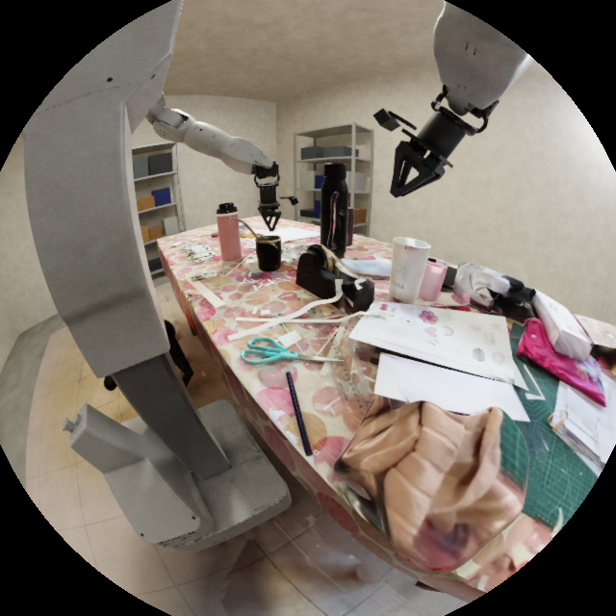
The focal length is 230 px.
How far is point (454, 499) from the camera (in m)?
0.125
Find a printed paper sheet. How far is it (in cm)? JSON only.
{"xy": [479, 329], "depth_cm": 36.9}
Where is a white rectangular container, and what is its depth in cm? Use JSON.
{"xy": [562, 336], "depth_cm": 27.8}
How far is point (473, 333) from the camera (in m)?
0.369
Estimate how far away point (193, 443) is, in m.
0.481
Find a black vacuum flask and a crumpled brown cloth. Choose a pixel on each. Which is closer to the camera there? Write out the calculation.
Black vacuum flask: at (329, 192), depth ≈ 64.9 cm
Crumpled brown cloth: at (410, 474), depth ≈ 15.2 cm
Comparison: 15.2 < 64.9
Closer to the camera: crumpled brown cloth
